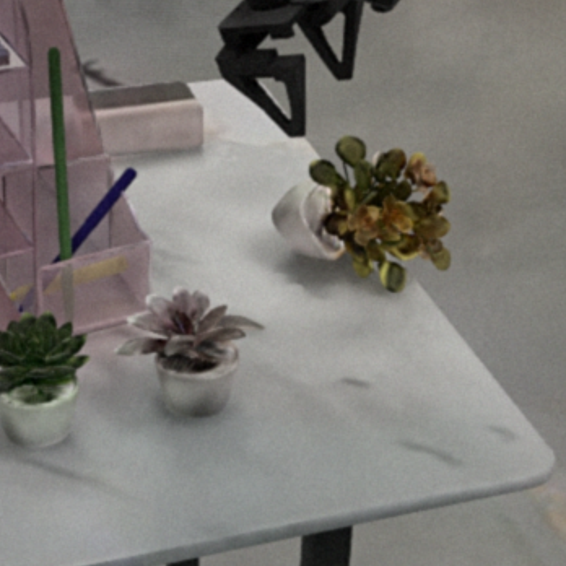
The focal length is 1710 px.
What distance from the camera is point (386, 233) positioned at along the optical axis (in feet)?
4.523

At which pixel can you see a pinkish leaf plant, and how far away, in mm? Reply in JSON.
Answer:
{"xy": [191, 368], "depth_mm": 1215}

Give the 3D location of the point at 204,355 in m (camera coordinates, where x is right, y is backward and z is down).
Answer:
(-0.057, -1.230, 0.052)

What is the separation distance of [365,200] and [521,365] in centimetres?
135.3

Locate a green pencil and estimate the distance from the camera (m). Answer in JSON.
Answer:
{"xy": [56, 85], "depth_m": 1.327}

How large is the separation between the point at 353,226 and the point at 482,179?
1.916m

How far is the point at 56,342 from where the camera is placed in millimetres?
1196

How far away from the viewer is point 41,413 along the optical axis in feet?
3.836

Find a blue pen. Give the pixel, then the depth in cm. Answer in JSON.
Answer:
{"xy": [129, 178], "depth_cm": 133.8}

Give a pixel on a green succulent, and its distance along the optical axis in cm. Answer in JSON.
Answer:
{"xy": [28, 363], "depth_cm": 116.8}

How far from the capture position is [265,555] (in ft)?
7.405

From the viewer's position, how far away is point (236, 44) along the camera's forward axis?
128.0cm

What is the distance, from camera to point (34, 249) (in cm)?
126.6

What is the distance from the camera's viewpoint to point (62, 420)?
1.183 meters

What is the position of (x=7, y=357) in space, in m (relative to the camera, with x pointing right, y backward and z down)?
(-0.187, -1.167, 0.050)

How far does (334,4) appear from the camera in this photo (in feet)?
4.244

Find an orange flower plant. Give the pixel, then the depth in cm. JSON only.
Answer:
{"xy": [321, 220], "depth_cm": 139.9}
